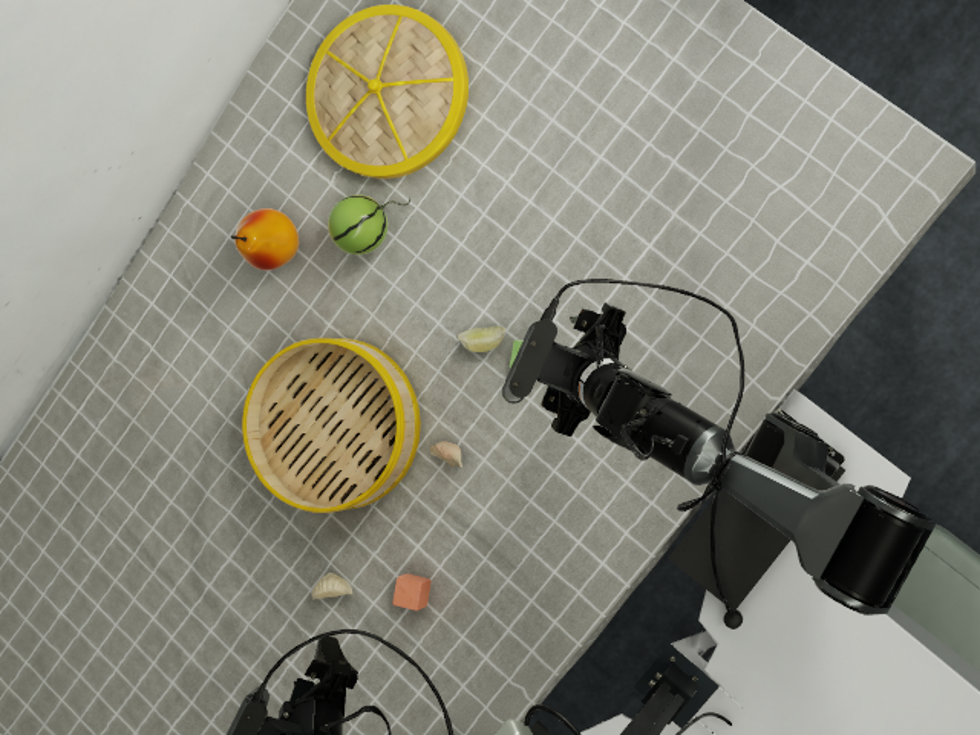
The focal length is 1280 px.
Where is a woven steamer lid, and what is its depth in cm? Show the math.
Position in the image: (388, 58)
Edges: (348, 169), (425, 14)
Size in the image = √((425 − 348)² + (169 − 14)²) = 173 px
True size ≈ 21.7 cm
Depth = focal length × true size ÷ size in the image = 1280 × 21.7 ÷ 173 = 160.6 cm
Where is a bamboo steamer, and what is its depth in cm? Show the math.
Position in the image: (273, 374)
Edges: (241, 425), (421, 425)
Size in the image = 421 − 241 = 180 px
True size ≈ 23.1 cm
Depth = focal length × true size ÷ size in the image = 1280 × 23.1 ÷ 180 = 164.3 cm
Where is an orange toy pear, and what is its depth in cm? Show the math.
Position in the image: (273, 228)
Edges: (245, 216), (289, 260)
Size in the image = √((289 − 245)² + (260 − 216)²) = 62 px
True size ≈ 7.8 cm
Depth = focal length × true size ÷ size in the image = 1280 × 7.8 ÷ 62 = 161.0 cm
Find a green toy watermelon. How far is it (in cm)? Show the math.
Position in the image: (346, 218)
Edges: (364, 253), (370, 197)
Size in the image = √((370 − 364)² + (253 − 197)²) = 56 px
True size ≈ 7.0 cm
Depth = focal length × true size ÷ size in the image = 1280 × 7.0 ÷ 56 = 160.0 cm
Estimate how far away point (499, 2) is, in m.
1.58
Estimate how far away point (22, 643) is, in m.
1.80
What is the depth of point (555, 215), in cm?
155.4
